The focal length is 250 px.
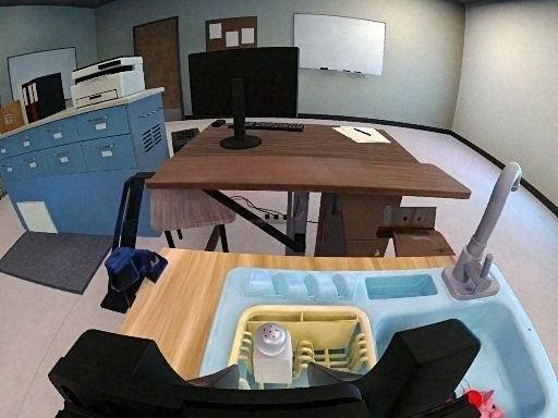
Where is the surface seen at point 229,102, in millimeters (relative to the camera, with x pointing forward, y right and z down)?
(1067, -225, -482)

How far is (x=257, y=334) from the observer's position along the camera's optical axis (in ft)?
0.580

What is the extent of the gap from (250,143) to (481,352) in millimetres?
1091

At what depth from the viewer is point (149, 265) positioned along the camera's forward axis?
37.7 cm

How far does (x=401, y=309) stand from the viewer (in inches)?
9.46

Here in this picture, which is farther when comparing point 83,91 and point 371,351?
point 83,91

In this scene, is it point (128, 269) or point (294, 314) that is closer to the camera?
point (294, 314)

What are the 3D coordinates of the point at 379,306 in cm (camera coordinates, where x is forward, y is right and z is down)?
(24.6, 10.9, 10.6)

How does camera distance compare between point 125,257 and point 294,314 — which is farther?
point 125,257

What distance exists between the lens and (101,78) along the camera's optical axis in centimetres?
103.8

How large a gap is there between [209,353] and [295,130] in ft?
4.110

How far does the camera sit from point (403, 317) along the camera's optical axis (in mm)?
239

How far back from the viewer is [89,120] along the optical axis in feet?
3.518

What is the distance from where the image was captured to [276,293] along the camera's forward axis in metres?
0.259

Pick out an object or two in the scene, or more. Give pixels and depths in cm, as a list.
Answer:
- grey faucet handle [488,261]: 19.3 cm
- blue clamp [148,265]: 37.4 cm
- white shaker [276,340]: 17.2 cm
- grey faucet spout [490,219]: 20.6 cm

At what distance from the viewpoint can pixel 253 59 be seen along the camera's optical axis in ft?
3.066

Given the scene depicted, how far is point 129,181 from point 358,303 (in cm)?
74.2

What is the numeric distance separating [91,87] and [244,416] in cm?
164.5
